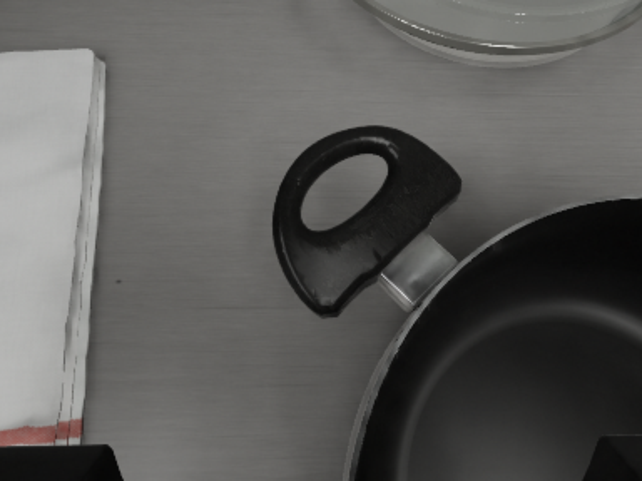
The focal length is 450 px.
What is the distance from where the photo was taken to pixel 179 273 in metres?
0.273

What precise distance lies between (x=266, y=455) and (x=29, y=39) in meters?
0.330

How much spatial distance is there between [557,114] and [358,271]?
0.230 m

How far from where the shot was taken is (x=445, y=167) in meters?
0.177

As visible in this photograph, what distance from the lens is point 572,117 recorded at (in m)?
0.300

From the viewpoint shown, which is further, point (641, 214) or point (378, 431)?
point (378, 431)

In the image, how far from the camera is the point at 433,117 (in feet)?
0.998

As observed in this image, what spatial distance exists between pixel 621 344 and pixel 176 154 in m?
0.298

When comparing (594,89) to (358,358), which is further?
(594,89)

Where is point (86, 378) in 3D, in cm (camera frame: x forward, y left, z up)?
(25.3, 12.6, -7.4)

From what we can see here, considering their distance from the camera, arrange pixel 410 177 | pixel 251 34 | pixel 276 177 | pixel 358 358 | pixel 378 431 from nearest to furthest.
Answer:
pixel 410 177 < pixel 378 431 < pixel 358 358 < pixel 276 177 < pixel 251 34

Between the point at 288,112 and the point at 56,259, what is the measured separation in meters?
0.168

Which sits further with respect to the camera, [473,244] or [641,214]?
[473,244]

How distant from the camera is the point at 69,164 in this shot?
11.46 inches

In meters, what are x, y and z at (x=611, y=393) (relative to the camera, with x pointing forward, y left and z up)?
(0.234, -0.161, -0.085)

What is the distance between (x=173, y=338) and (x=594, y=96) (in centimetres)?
32.6

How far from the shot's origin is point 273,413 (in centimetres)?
24.3

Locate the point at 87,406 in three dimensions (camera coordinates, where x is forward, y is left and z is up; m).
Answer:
(0.250, 0.123, -0.089)

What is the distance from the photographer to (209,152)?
301mm

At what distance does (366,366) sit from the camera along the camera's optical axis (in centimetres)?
24.9

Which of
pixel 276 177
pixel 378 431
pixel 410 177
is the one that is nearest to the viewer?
pixel 410 177

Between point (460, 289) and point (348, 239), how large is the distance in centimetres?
9.1

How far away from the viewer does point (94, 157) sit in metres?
0.300
